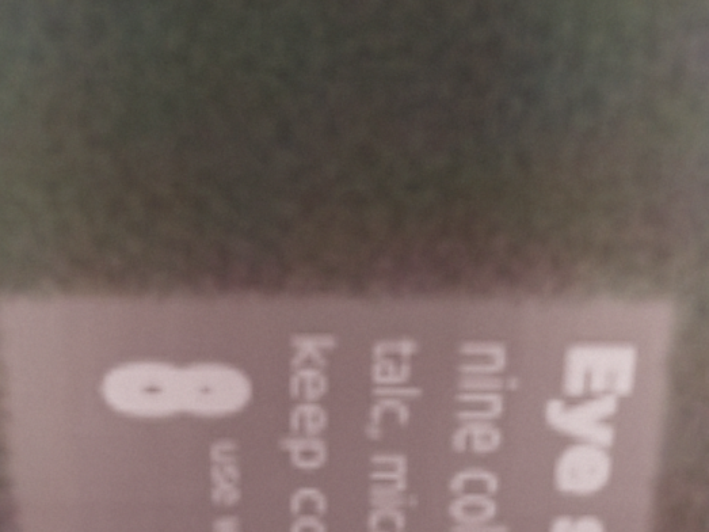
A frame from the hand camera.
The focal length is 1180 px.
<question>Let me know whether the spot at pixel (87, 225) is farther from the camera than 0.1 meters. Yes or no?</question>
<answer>no</answer>
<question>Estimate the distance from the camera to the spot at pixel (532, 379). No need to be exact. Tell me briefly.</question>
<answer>Its depth is about 0.05 meters.</answer>
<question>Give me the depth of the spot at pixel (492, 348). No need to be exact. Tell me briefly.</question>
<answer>Its depth is about 0.05 meters.</answer>
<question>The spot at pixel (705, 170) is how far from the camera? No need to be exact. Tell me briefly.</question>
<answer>I'd estimate 0.05 meters.</answer>
